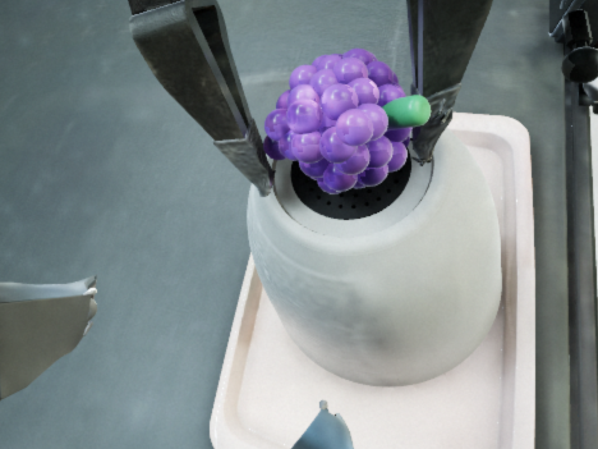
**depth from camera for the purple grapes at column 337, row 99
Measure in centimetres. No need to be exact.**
16 centimeters

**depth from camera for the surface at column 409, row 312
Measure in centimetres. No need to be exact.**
21 centimeters

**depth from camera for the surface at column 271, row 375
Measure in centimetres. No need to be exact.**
30 centimeters

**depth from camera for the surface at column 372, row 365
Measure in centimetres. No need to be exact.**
25 centimeters

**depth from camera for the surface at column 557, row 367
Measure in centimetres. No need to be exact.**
27 centimeters

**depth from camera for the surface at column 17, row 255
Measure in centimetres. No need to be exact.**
38 centimeters

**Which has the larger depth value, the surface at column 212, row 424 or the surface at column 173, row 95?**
The surface at column 212, row 424

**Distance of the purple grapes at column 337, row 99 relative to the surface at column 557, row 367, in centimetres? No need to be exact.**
19 centimeters

